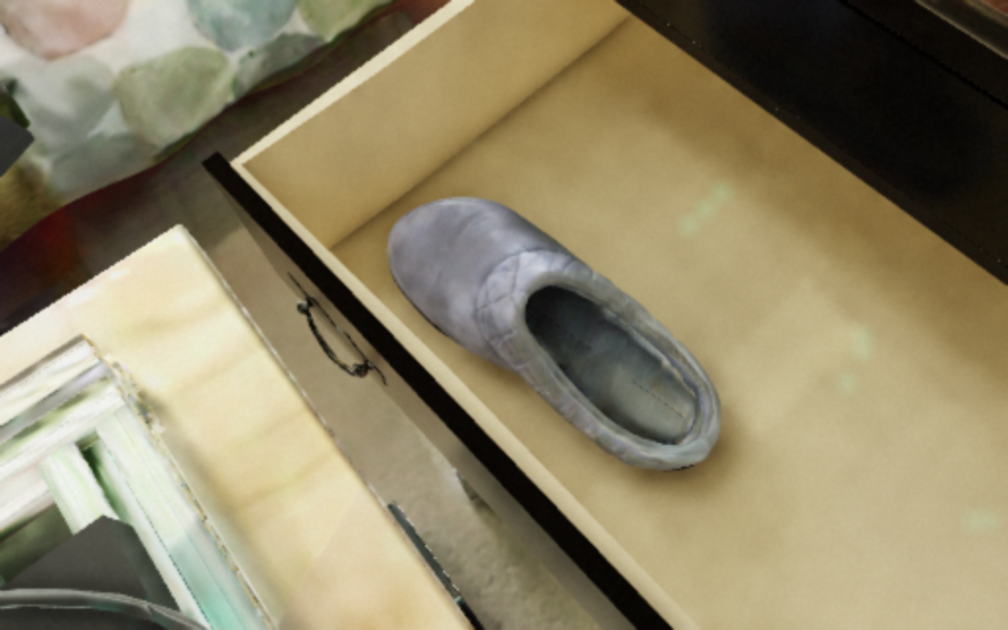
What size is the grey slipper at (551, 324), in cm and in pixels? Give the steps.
True span ≈ 25.7 cm
Edges: (402, 216), (714, 443)
Span in the image = √((714 - 402)² + (443 - 216)²) = 386 px
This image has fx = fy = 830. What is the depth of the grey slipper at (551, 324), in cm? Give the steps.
Depth = focal length · true span / span in the image = 830 · 25.7 / 386 = 55.3 cm
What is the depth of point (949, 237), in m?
0.441
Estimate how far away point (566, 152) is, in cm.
65.3
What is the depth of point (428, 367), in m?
0.442
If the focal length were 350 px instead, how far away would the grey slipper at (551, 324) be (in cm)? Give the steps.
Depth = focal length · true span / span in the image = 350 · 25.7 / 386 = 23.3 cm
